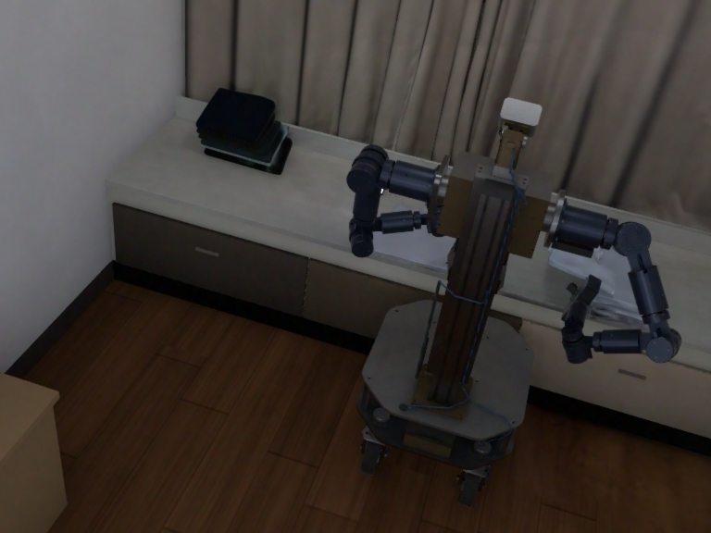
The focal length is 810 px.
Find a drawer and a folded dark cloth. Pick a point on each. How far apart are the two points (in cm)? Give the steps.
Drawer: at (268, 276), depth ≈ 320.0 cm
Folded dark cloth: at (236, 124), depth ≈ 330.4 cm
Gap in the image plane ≈ 63.6 cm
Depth gap = 330.4 - 320.0 = 10.4 cm
Distance = sqrt(gap in the image plane^2 + depth gap^2) = sqrt(63.6^2 + 10.4^2) = 64.4 cm
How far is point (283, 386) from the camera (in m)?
3.09
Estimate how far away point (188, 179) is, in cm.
323.5
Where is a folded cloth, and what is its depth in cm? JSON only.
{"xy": [281, 136], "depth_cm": 341.3}
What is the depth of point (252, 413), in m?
2.97
